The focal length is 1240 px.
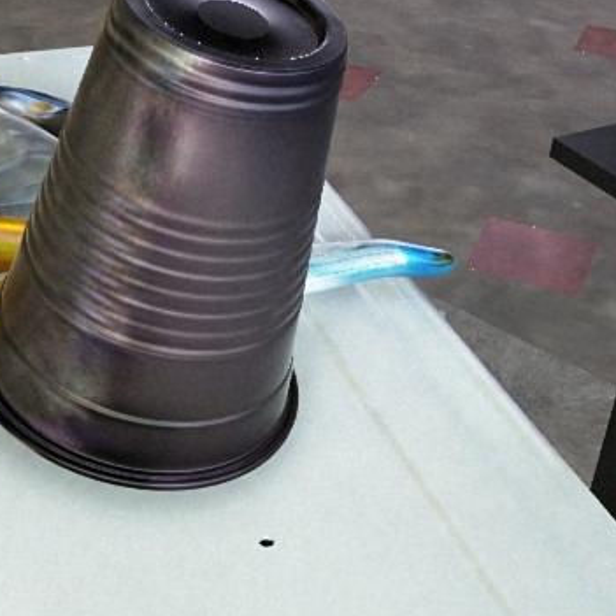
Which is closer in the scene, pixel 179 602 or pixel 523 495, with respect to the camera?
pixel 179 602

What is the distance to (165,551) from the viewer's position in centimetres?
25.6

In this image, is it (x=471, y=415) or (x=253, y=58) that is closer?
(x=253, y=58)

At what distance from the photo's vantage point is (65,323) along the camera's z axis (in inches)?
9.95

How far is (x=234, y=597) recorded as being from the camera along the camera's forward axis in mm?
247

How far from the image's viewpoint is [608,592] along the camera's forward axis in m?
0.256

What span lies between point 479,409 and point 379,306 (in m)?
0.050

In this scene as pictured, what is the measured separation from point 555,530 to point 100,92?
0.134m

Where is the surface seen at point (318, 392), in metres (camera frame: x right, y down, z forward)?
(0.003, 0.021, 0.308)

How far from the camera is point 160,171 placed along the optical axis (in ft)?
0.753

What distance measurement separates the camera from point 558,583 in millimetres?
256

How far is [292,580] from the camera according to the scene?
25.2 cm

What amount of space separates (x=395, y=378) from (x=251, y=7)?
0.361ft

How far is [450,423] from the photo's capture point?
0.985ft

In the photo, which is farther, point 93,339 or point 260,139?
point 93,339

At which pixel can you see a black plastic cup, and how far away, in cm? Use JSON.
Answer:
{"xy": [197, 53], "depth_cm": 21.8}

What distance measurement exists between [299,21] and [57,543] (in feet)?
0.385

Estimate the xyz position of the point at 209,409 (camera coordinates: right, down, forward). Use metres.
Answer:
(-0.021, 0.022, 0.262)
